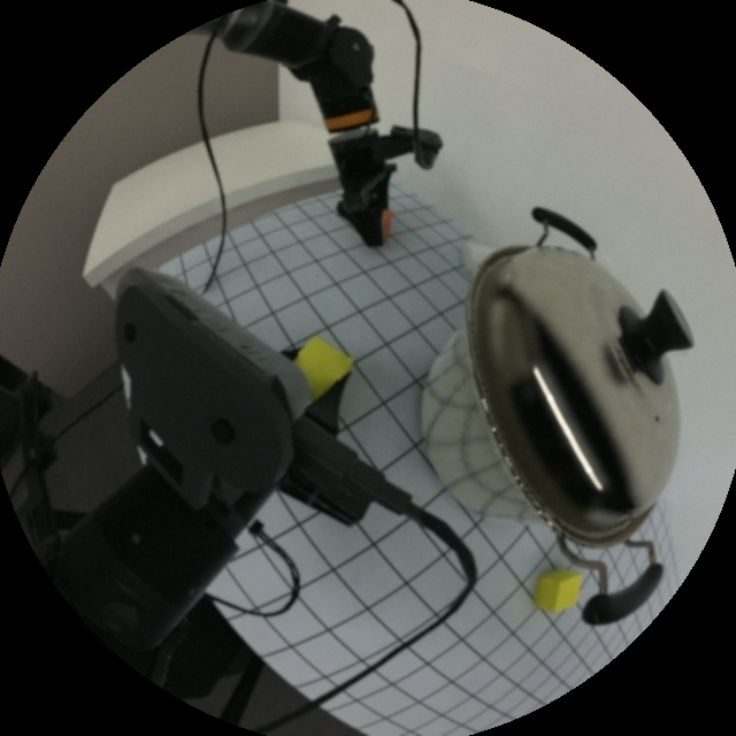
depth of the spot at (296, 504)
In centimeters, please. Answer: 18.2 centimetres
Please tell me the depth of the spot at (362, 109) as seen from the camera. In centimeters, please. Answer: 16.2 centimetres
Is the silver pot at (489, 478) less than 30 centimetres away from where the picture was taken? Answer: yes
From the camera's point of view, how much farther is the spot at (357, 245) than the yellow block at (564, 583)? In centimeters, please. Answer: 18.4 centimetres
